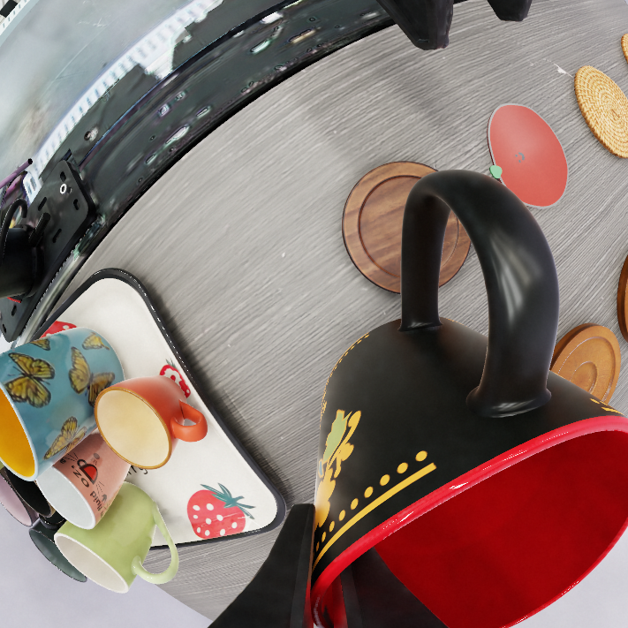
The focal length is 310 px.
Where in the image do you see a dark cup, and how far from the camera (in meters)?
(540, 488), 0.094 meters

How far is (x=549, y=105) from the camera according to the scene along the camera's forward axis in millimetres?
168

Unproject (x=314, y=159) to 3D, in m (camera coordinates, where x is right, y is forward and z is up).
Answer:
(0.000, 0.193, 0.104)

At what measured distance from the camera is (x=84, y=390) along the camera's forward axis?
17.2cm

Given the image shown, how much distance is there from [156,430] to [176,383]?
0.144 feet

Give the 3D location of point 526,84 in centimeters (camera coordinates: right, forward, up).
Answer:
(17.7, 16.6, 19.3)

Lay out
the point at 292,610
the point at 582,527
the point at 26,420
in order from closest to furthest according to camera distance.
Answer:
1. the point at 292,610
2. the point at 582,527
3. the point at 26,420

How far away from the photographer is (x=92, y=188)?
20.0 cm

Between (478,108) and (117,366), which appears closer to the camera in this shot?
(478,108)

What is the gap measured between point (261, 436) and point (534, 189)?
291 mm

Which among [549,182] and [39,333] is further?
[39,333]

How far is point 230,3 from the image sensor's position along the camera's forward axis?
160 mm

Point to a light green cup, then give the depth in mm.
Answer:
(117, 570), 157 mm

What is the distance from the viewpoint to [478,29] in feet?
0.520

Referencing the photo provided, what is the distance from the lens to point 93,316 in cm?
22.0

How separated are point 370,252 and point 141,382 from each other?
176mm

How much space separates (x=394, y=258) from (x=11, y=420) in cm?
31.9

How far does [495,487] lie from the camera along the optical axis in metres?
0.120

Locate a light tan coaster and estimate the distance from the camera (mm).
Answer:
[609,117], 154 mm

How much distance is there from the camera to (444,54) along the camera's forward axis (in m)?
0.168
